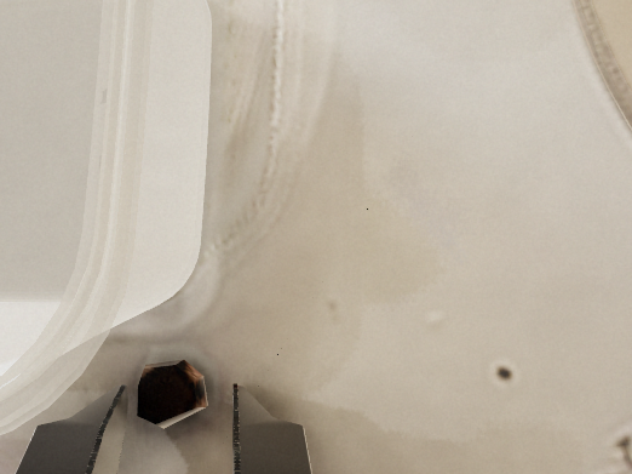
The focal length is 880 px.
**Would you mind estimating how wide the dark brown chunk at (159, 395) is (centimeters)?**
1.5 centimeters

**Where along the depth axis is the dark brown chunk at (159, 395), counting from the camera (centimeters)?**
19.9 centimeters

